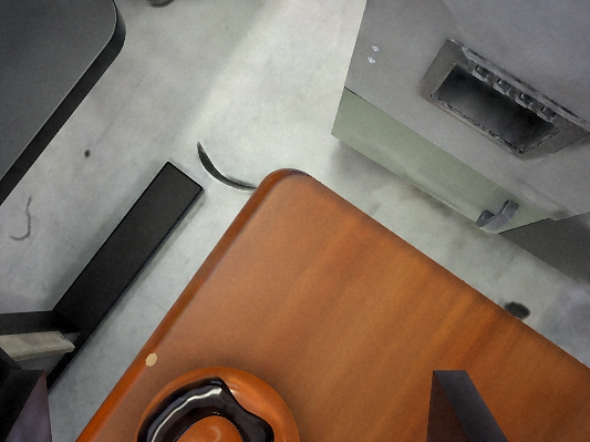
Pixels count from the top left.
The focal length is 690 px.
the point at (362, 403) in-plane gripper correction - Right by 4.5 centimeters and down by 5.9 centimeters.
gripper-frame up/down to the point at (292, 432) - Down by 5.7 centimeters.
side shift to align with the point at (0, 343) - Left by 13.7 centimeters.
